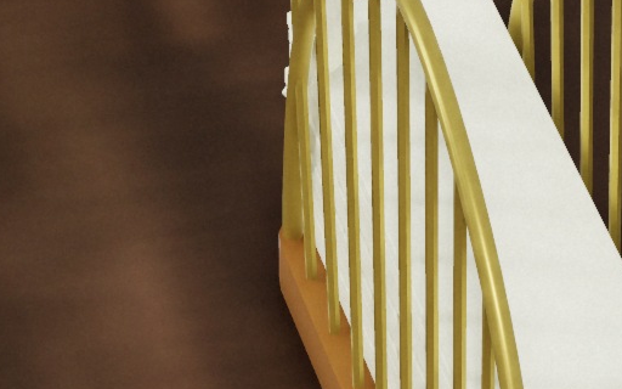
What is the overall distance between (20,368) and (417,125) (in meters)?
0.087

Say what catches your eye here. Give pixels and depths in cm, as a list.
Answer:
- gold wire napkin holder [324, 326]: 82.7 cm

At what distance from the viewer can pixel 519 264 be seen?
0.779 meters

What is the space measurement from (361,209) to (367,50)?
0.033 m

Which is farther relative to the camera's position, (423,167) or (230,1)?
(230,1)

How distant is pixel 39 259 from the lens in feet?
2.808

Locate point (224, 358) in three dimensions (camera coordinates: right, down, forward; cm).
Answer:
(-1.5, 2.9, 83.8)

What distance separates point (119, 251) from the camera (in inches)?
33.76

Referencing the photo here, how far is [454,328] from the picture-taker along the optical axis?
2.413ft

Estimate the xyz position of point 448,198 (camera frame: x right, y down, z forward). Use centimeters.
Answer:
(2.3, 0.1, 79.1)

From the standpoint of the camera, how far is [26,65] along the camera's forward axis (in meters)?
0.895

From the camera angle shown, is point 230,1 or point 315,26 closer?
point 315,26

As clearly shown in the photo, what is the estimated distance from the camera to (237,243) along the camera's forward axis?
85.9 cm

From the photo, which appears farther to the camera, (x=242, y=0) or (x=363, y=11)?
(x=242, y=0)

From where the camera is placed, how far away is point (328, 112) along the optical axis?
799 millimetres

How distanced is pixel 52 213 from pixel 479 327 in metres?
0.123

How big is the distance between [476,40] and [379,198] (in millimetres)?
58

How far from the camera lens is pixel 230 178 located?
872 millimetres
